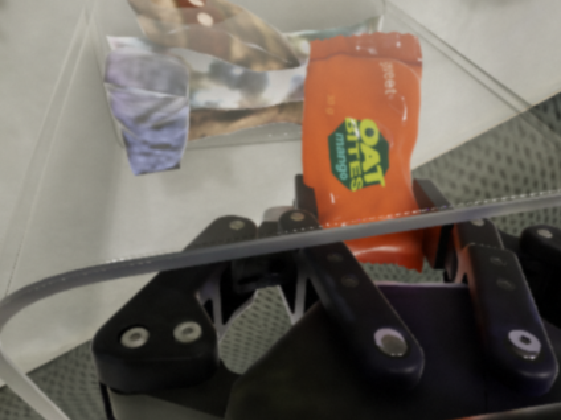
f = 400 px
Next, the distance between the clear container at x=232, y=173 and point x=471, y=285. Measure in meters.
0.062
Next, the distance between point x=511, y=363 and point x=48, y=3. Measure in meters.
0.201
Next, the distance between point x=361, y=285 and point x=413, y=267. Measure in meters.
0.075
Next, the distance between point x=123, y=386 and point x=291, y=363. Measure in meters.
0.032
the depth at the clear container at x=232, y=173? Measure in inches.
3.2
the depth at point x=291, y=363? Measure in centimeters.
7.6
